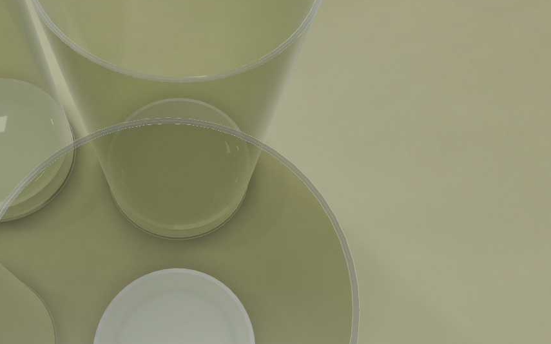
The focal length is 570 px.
(1) What distance separates the surface at column 531, row 327 from the camera (m)? A rough figure will do. Leave out the unit.
Solution: 0.27
(2) What's the z-distance of the surface at column 356, row 42 from the camera (m)? A rough figure will do. Leave out the unit.
Solution: 0.31
(3) If I'm looking through this camera, how far away is the surface at column 428, row 114 (m)? A rough figure will do. Leave out the unit.
Solution: 0.30
(4) The surface at column 449, row 72: more than 0.5 m from the lens or not?
Solution: Nope.
(5) Check whether the distance from the camera to the surface at column 400, row 86 exceeds 0.51 m.
Solution: Nope.
